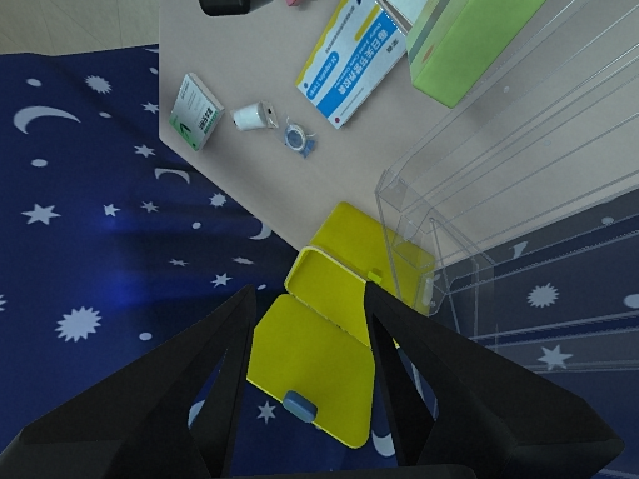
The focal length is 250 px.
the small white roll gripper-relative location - Left: 8.5 centimeters, then up: 6.0 centimeters, then forward: 33.6 centimeters.
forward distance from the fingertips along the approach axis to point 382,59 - 23.1 centimeters.
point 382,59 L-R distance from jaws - Right: 8.4 centimeters.
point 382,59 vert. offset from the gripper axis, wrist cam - Up: 11.9 centimeters.
